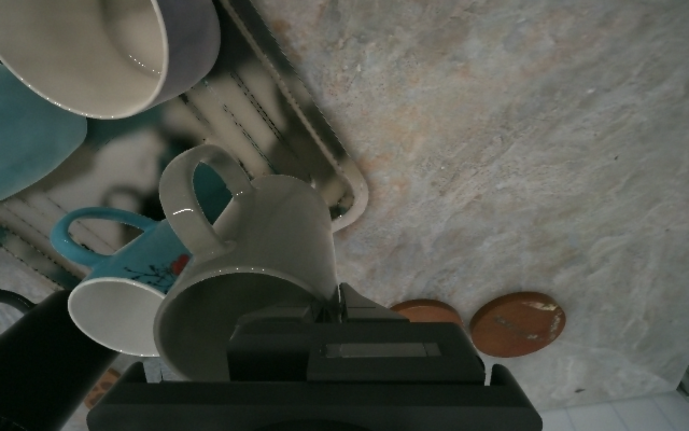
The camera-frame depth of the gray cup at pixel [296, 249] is 137 mm.
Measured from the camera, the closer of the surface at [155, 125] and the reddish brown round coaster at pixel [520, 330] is the surface at [155, 125].
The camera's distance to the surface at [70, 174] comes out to 271 mm.
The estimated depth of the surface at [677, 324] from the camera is 384 mm.
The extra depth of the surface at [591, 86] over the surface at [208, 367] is 85 mm.
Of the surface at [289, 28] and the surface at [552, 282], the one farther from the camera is the surface at [552, 282].
